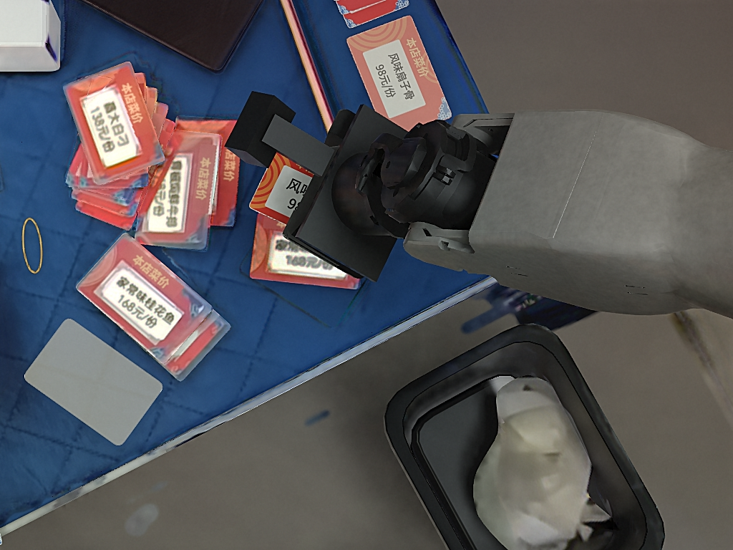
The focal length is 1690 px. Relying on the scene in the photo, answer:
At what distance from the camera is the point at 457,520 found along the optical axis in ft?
6.295

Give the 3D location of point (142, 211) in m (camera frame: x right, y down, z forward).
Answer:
(-0.179, -0.050, 1.346)

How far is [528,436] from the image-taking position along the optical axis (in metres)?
1.863

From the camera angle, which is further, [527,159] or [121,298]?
[121,298]

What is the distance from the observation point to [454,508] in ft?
6.296

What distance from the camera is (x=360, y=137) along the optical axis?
114.5cm

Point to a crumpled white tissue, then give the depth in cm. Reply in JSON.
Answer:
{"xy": [551, 478], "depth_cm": 185.7}

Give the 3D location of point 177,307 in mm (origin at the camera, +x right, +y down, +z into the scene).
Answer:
(-148, 26, 1332)

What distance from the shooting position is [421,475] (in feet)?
5.811

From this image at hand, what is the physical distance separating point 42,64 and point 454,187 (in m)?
0.468

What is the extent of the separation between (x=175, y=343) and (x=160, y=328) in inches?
0.66

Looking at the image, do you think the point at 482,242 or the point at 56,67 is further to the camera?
the point at 56,67

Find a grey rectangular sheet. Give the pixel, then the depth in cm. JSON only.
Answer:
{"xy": [117, 382], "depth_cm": 132.5}

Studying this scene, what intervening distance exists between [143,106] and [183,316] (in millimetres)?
173

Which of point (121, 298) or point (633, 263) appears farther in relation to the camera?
point (121, 298)

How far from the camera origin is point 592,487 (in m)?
1.928

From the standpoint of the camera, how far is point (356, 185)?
1.074 meters

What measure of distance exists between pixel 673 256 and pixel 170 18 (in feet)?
1.921

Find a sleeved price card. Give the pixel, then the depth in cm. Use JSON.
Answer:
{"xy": [182, 359], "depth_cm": 132.9}

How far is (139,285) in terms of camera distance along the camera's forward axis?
1.333 metres
